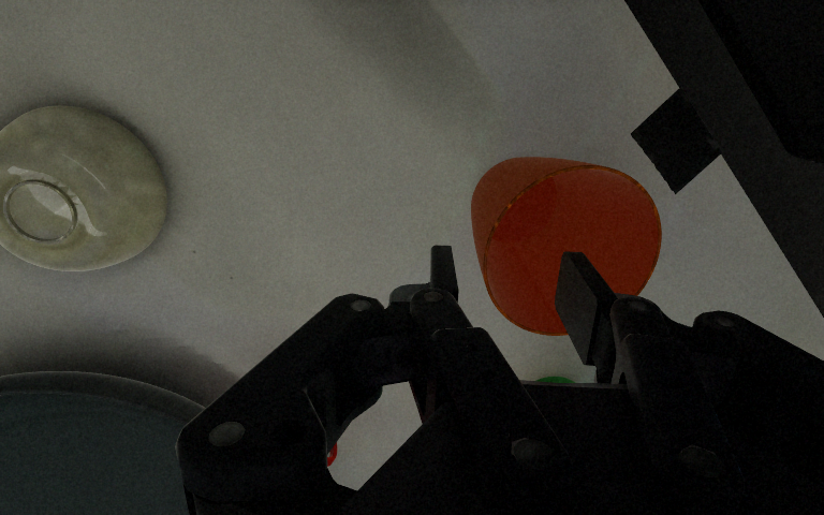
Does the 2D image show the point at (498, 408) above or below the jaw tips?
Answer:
below
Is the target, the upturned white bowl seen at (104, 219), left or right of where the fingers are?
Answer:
left
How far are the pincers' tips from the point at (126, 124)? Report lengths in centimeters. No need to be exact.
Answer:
20 cm
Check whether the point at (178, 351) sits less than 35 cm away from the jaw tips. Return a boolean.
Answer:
true
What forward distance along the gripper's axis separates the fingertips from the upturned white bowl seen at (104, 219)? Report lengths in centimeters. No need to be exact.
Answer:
5 cm
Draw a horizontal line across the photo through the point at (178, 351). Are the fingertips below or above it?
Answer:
above
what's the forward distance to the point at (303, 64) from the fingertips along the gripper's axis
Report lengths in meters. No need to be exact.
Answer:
0.10 m
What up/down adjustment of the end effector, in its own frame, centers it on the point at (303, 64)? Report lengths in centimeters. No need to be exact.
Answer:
up 7 cm
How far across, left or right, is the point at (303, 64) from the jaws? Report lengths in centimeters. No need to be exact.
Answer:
left 9 cm
